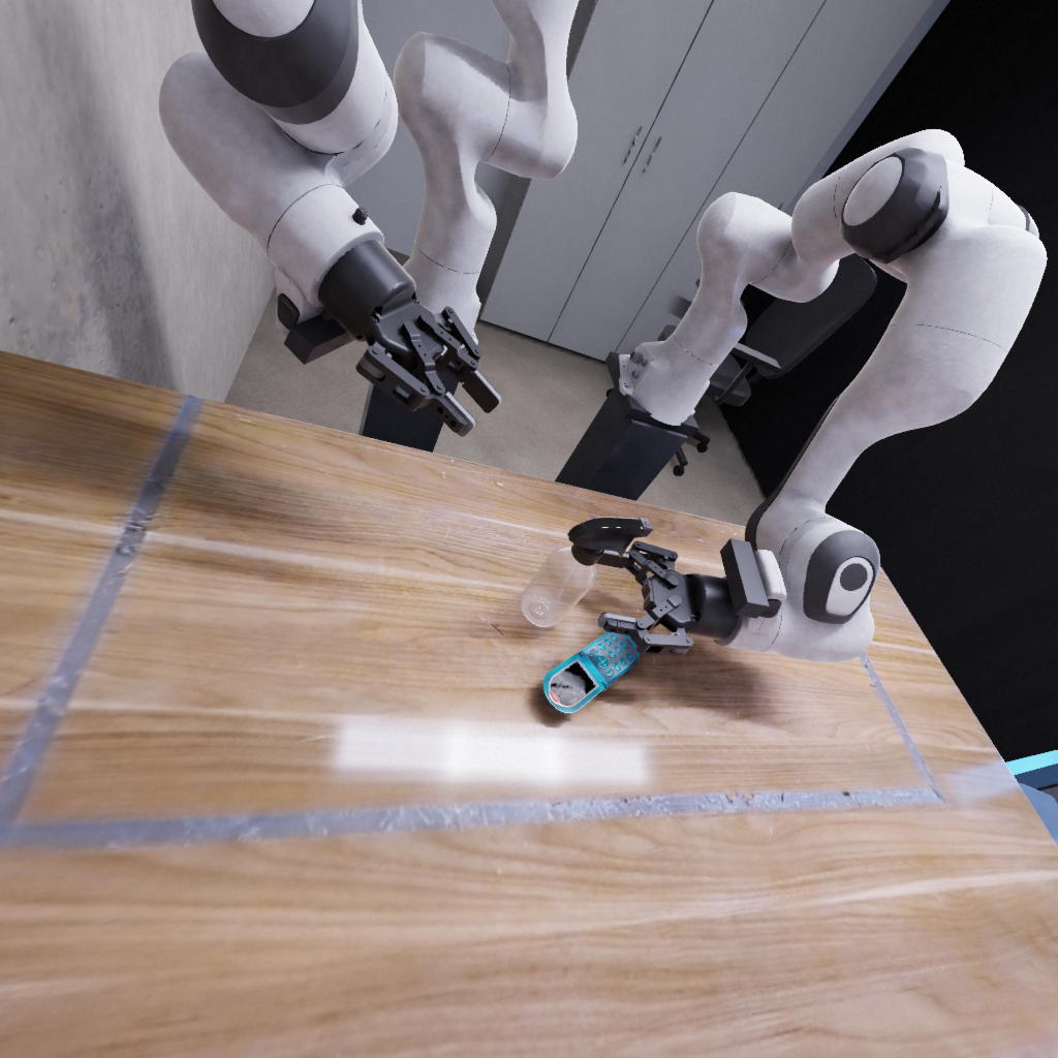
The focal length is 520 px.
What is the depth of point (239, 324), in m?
1.80
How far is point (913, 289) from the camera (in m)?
0.54
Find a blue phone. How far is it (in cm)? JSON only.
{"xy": [602, 672], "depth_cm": 61.5}
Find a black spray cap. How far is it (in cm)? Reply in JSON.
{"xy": [587, 532], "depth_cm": 52.6}
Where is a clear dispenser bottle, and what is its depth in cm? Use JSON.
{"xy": [563, 586], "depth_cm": 57.3}
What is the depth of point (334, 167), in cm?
43.3
